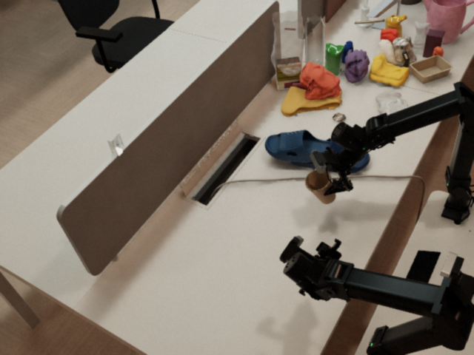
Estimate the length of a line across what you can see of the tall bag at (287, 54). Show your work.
Actual size ≈ 31.8 cm
Opposite edges: (286, 88), (289, 10)
Apparent size = sqrt((289 - 286)^2 + (88 - 10)^2) = 78 px
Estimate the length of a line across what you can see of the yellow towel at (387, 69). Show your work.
Actual size ≈ 15.7 cm
Opposite edges: (371, 65), (408, 76)
Apparent size = sqrt((408 - 371)^2 + (76 - 65)^2) = 39 px
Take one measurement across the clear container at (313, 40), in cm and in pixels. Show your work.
Actual size ≈ 7.8 cm
Opposite edges: (305, 40), (324, 40)
Apparent size = 324 - 305 = 19 px
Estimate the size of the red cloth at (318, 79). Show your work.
Actual size ≈ 16.3 cm
Opposite edges: (299, 81), (339, 78)
Apparent size = sqrt((339 - 299)^2 + (81 - 78)^2) = 40 px
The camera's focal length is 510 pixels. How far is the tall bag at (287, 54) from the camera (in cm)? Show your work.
Depth = focal length * actual size / apparent size = 510 * 31.8 / 78 = 207.9 cm
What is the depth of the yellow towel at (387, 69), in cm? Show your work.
Depth = focal length * actual size / apparent size = 510 * 15.7 / 39 = 205.3 cm
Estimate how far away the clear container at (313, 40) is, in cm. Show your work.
Depth = focal length * actual size / apparent size = 510 * 7.8 / 19 = 209.4 cm
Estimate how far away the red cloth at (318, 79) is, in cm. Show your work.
Depth = focal length * actual size / apparent size = 510 * 16.3 / 40 = 207.8 cm
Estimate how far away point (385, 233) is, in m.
2.482
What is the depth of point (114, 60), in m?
2.928
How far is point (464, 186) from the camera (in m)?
1.512
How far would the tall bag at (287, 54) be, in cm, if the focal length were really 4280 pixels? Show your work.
Depth = focal length * actual size / apparent size = 4280 * 31.8 / 78 = 1744.9 cm
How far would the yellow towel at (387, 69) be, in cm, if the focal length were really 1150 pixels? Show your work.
Depth = focal length * actual size / apparent size = 1150 * 15.7 / 39 = 462.9 cm
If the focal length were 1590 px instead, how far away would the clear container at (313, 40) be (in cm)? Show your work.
Depth = focal length * actual size / apparent size = 1590 * 7.8 / 19 = 652.7 cm
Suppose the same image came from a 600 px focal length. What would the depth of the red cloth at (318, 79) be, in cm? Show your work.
Depth = focal length * actual size / apparent size = 600 * 16.3 / 40 = 244.5 cm
